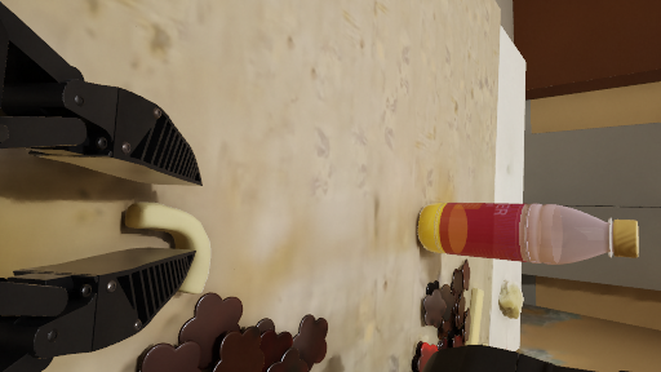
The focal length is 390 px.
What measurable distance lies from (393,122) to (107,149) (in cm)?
29.3

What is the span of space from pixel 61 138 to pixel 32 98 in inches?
0.54

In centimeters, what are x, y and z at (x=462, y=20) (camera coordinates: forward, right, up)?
(52.0, 17.7, 22.2)

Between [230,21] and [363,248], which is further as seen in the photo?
[363,248]

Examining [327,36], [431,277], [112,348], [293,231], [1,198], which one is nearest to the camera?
[1,198]

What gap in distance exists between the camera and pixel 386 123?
1.207ft

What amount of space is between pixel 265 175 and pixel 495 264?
48.5 centimetres

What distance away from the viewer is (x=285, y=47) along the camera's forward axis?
268 mm

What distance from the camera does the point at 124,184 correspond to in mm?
185

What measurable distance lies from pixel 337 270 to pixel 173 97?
177 mm

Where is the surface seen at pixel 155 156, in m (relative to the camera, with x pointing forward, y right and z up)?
(0.143, -0.064, 0.011)

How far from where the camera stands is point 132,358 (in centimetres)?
18.7

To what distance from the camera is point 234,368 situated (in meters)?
0.220

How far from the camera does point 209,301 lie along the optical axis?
0.217m

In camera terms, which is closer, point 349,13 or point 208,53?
point 208,53

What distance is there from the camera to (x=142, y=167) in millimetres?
136

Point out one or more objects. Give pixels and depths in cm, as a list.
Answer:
- plastic bottle (581, 237): 31.9 cm
- curved yellow block (168, 220): 18.0 cm
- brown flower-shaped disc (211, 328): 21.7 cm

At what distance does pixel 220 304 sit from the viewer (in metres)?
0.222
